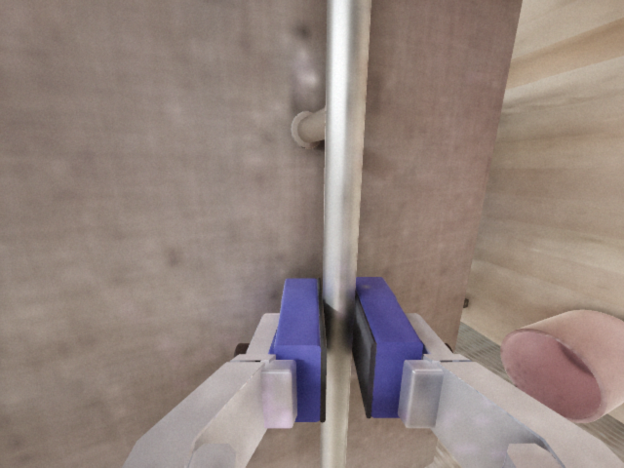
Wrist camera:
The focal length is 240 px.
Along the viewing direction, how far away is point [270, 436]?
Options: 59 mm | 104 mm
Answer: 104 mm
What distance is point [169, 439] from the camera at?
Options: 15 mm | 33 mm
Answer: 33 mm
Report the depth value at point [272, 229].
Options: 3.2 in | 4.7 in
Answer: 3.2 in
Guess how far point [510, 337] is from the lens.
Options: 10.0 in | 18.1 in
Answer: 10.0 in
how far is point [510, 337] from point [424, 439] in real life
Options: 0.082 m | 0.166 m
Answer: 0.166 m
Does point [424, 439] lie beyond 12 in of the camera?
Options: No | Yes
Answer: No
